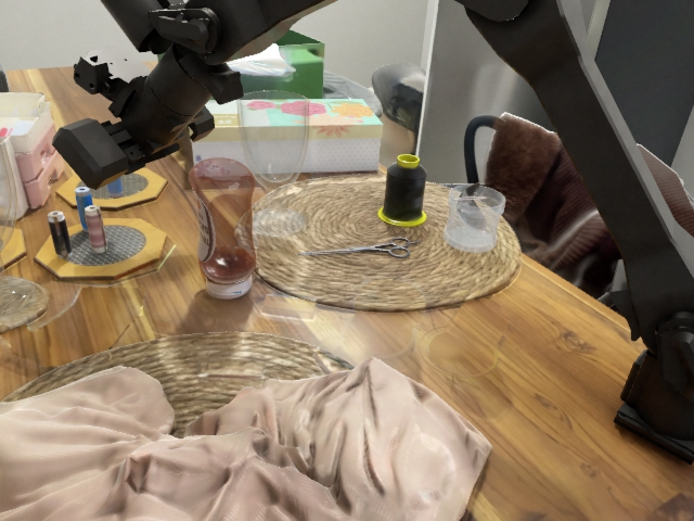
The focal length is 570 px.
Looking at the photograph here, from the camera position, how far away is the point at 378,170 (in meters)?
0.92

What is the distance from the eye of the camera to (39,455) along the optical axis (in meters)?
0.36

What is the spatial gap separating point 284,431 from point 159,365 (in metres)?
0.16

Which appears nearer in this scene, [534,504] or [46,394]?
[534,504]

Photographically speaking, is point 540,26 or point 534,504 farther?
point 534,504

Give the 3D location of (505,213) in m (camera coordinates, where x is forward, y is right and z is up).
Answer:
(1.068, 0.296, 0.088)

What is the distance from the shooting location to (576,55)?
14.60 inches

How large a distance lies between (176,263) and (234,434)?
338 millimetres

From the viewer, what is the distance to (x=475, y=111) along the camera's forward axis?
210.0 centimetres

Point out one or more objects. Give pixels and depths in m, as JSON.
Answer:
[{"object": "clear glass", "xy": [285, 132], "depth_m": 0.644}, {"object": "floral gift box", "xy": [348, 149], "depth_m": 0.894}, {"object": "black thread cone", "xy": [406, 167], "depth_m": 0.727}, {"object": "sauce bottle", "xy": [229, 238], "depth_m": 0.552}, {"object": "clear round plastic container", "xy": [472, 221], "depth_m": 0.683}]

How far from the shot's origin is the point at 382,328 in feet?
1.88

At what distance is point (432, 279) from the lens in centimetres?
64.6

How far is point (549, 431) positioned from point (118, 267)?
18.39 inches

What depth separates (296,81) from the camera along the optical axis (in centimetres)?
103.2

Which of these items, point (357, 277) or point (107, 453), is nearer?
point (107, 453)

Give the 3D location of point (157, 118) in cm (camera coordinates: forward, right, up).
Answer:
(56.1, -18.5, 13.8)

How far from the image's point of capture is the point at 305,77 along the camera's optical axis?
1.04 metres

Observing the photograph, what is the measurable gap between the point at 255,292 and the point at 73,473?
0.29m
